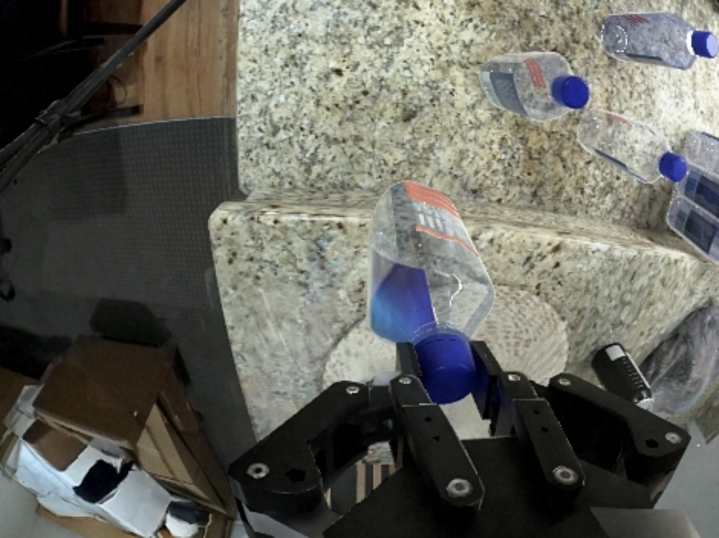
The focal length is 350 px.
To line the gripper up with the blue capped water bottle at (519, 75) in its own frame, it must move 19.8 centimeters up.
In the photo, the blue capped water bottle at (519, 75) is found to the right of the gripper.
